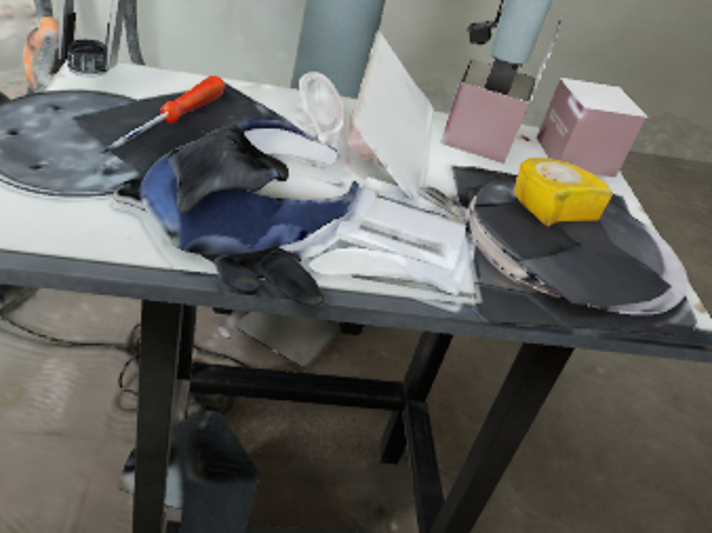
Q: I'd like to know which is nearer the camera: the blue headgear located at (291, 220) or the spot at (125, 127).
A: blue headgear located at (291, 220)
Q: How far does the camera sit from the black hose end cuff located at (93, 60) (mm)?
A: 752
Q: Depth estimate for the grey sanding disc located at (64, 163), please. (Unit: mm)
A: 693
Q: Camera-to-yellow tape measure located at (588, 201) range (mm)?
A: 758
